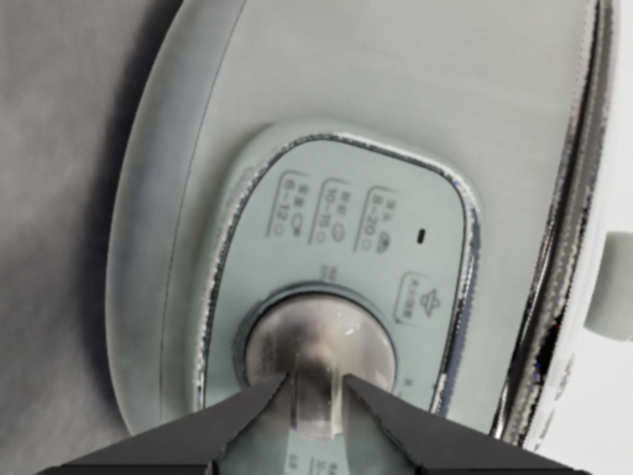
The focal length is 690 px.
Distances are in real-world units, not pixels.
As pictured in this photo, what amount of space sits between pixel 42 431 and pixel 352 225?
125 millimetres

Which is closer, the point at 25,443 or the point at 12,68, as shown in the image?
the point at 12,68

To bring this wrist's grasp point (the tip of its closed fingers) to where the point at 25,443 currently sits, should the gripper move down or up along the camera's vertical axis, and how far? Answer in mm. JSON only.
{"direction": "down", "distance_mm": 27}

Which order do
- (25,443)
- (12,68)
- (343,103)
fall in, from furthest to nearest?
1. (25,443)
2. (343,103)
3. (12,68)

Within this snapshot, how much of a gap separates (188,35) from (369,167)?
7.0cm

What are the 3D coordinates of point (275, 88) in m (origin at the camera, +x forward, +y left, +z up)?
(0.188, 0.011, 0.041)

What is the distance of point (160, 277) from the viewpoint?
0.192m

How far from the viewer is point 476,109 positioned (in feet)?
0.601

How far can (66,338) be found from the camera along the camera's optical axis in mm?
220

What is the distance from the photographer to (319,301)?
0.560ft

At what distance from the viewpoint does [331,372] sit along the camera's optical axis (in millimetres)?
165

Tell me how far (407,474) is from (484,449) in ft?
0.041

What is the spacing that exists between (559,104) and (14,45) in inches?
5.44

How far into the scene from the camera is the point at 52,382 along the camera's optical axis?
218 millimetres

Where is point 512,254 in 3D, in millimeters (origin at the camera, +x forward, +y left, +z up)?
(177, -50, -4)

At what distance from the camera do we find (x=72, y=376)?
0.230 metres

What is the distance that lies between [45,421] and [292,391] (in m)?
0.093

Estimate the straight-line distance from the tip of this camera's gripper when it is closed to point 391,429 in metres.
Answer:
0.056

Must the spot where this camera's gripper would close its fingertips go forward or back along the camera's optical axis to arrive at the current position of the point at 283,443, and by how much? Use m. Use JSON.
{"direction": "back", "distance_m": 0.019}

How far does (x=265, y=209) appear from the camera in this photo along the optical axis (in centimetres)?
17.4

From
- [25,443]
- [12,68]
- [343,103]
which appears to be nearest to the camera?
[12,68]

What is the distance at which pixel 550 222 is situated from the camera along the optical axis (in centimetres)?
17.6

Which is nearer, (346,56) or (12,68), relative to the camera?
(12,68)

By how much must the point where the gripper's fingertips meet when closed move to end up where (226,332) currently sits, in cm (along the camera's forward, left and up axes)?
(1.0, 2.3, 1.1)

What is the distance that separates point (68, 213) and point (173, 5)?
0.084 m

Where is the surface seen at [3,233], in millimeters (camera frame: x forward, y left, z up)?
(176, 80, 1)

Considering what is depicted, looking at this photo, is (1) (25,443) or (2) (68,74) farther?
(1) (25,443)
